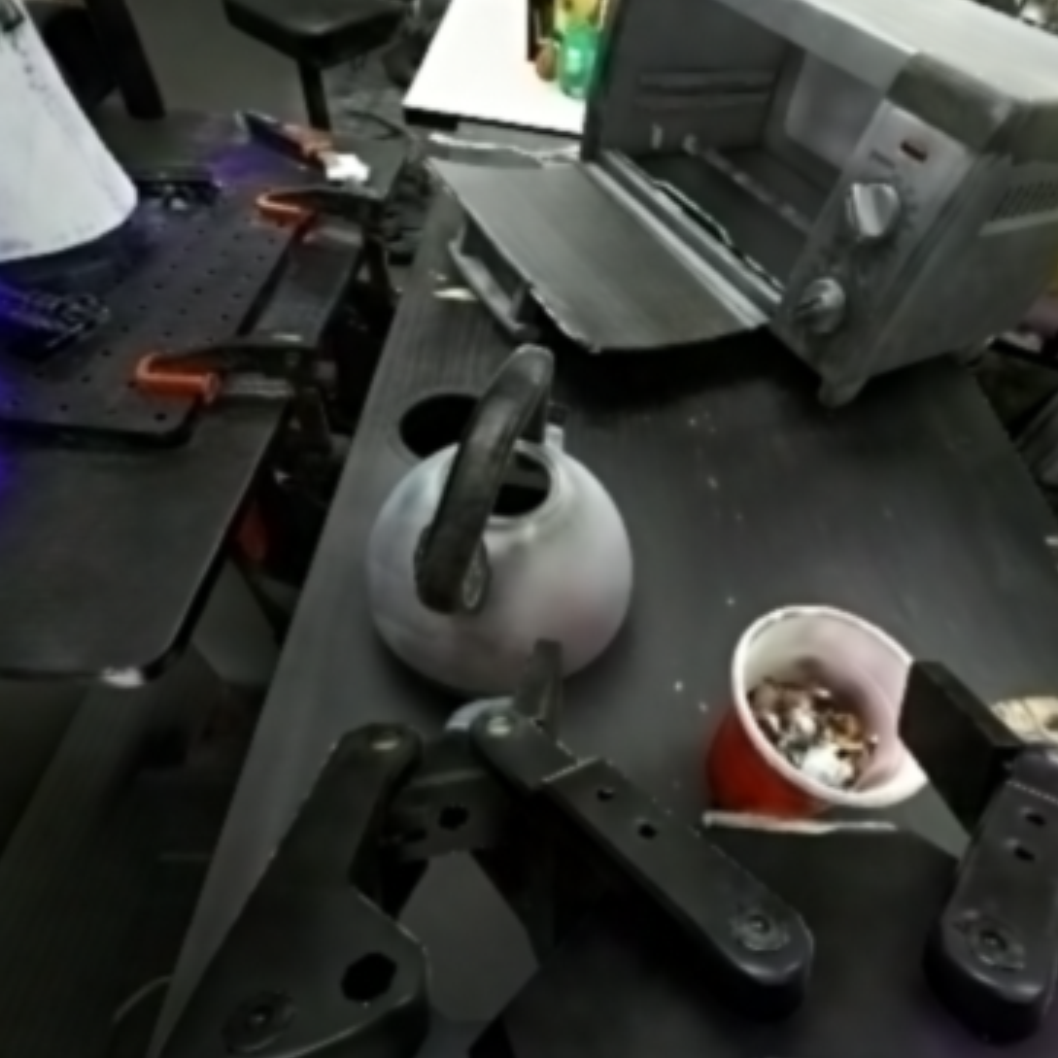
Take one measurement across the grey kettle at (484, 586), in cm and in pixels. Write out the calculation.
Real span ≈ 12.5 cm
Endpoints: (411, 670), (588, 469)
Span in the image = √((588 − 411)² + (670 − 469)²) = 268 px
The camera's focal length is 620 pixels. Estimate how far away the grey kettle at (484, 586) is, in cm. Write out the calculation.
Depth = focal length × real span ÷ span in the image = 620 × 12.5 ÷ 268 = 28.9 cm
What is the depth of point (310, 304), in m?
0.464
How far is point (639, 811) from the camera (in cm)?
8.5
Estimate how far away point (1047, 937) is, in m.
0.069
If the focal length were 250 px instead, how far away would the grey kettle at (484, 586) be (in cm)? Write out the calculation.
Depth = focal length × real span ÷ span in the image = 250 × 12.5 ÷ 268 = 11.7 cm
